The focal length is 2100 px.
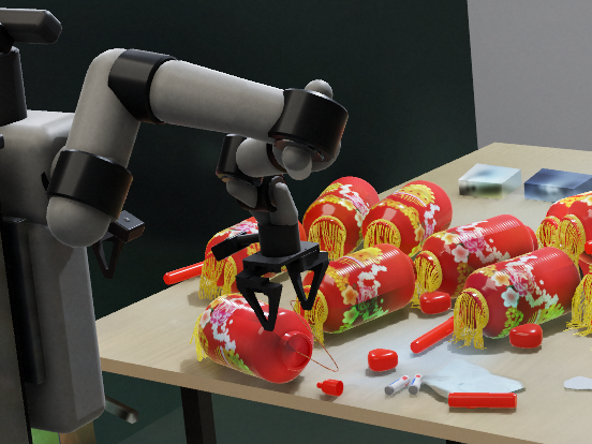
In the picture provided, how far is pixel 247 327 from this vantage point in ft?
9.984

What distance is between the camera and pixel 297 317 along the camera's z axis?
3.048m

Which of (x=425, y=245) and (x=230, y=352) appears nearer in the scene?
(x=230, y=352)

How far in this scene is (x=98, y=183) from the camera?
2.584 m

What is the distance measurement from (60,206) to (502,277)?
31.85 inches

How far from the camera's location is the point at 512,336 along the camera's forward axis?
3.102 metres

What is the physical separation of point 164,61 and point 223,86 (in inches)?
3.71

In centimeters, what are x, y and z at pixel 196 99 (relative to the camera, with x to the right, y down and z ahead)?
(-12.1, -15.0, 257.2)

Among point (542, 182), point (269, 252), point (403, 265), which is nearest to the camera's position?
point (269, 252)

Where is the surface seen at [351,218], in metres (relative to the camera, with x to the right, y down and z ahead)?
(0.094, -0.006, 3.578)

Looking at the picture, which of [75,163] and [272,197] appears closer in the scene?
[75,163]

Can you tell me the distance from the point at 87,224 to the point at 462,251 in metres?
0.889

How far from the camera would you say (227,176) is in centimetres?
281.7

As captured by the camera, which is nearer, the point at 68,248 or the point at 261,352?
the point at 68,248

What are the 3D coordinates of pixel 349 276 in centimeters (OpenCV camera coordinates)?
(8.1, 8.3, 321.8)

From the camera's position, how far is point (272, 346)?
3017mm

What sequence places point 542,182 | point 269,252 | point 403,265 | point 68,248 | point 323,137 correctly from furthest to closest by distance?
1. point 542,182
2. point 403,265
3. point 269,252
4. point 68,248
5. point 323,137

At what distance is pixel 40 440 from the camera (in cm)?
318.4

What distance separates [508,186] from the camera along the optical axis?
389.8 centimetres

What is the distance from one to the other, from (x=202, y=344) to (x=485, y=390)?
1.472 ft

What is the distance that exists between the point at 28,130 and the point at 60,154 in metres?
0.065

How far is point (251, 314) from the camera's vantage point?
3057 mm

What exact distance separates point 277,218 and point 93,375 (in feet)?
1.106
